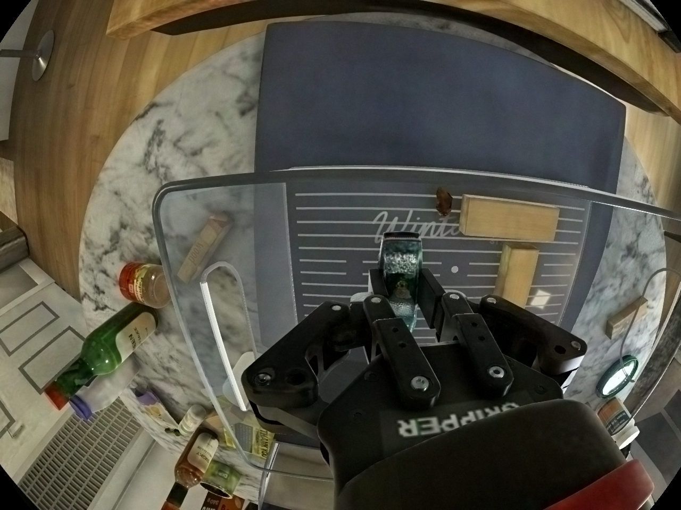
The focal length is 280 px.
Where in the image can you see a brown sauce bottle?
[189, 474]

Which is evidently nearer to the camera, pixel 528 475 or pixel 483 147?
pixel 528 475

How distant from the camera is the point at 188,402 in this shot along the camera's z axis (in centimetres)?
35.3

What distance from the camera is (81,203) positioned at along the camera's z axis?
43.30 inches

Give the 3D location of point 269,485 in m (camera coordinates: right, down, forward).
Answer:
(-0.108, 0.351, 0.307)

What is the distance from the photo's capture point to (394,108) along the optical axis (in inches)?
6.35

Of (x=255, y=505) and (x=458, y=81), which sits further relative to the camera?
(x=255, y=505)

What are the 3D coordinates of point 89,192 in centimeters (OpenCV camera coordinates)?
(-140.9, -35.0, 106.8)

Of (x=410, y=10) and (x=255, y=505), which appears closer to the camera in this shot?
(x=410, y=10)

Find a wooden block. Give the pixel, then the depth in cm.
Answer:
(517, 291), 17.7 cm

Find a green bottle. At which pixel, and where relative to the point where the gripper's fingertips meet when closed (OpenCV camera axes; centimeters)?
(127, 332), offset (-27.1, 6.8, 6.4)

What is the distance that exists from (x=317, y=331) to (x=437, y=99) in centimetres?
16.0

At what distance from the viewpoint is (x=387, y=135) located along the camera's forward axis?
0.549 feet

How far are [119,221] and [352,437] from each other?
334 mm

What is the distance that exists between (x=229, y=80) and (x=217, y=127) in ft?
0.14

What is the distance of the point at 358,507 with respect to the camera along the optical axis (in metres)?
0.04

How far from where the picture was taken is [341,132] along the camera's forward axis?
6.68 inches

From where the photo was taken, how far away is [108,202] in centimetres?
24.2

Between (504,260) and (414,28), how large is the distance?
176 mm

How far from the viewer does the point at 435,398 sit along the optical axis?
6.6cm
